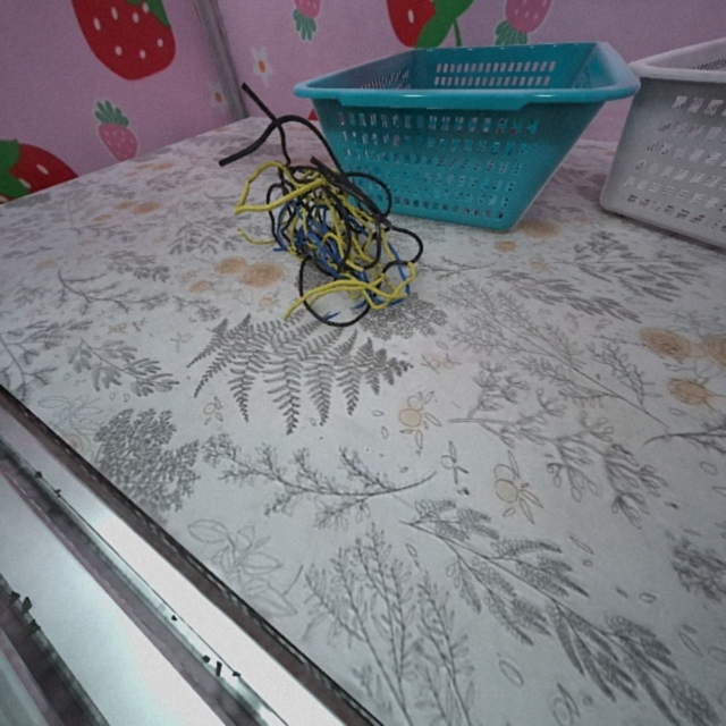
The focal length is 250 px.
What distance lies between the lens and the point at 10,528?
0.122 m

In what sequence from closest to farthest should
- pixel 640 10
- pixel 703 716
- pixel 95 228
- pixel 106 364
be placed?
pixel 703 716
pixel 106 364
pixel 95 228
pixel 640 10

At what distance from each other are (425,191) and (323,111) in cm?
15.3

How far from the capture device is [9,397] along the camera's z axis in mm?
191

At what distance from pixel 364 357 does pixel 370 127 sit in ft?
0.698

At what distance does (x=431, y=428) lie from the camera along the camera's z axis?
14.3 cm

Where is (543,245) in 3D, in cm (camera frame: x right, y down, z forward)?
(17.7, -11.5, 24.4)

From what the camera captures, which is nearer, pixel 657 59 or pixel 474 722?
pixel 474 722

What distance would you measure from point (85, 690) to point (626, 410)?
275 millimetres

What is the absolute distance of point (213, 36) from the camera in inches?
22.26

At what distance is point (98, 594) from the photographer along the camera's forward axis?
10.6 cm

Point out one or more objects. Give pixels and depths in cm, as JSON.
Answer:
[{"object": "black cable", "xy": [337, 177], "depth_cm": 14.7}, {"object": "yellow cable", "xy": [296, 193], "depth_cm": 13.4}, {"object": "teal plastic basket", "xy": [598, 84], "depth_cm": 20.8}]

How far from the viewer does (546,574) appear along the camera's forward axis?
0.343ft

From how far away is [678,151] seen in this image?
0.324m

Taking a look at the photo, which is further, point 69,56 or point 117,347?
point 69,56

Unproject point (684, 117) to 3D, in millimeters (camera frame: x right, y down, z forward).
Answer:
(247, -189, 191)

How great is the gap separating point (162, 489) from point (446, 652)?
148 millimetres

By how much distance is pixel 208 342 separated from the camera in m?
0.192
